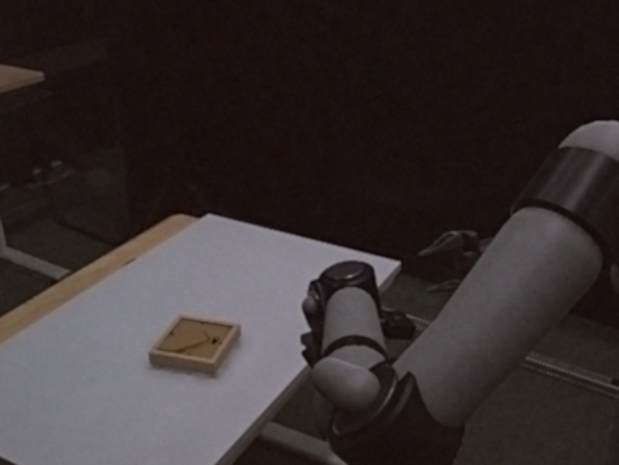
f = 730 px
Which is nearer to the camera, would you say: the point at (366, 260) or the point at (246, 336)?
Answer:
The point at (246, 336).
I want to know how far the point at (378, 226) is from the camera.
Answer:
263cm.
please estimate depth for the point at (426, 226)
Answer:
253cm.
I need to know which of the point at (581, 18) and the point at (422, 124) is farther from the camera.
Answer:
The point at (422, 124).
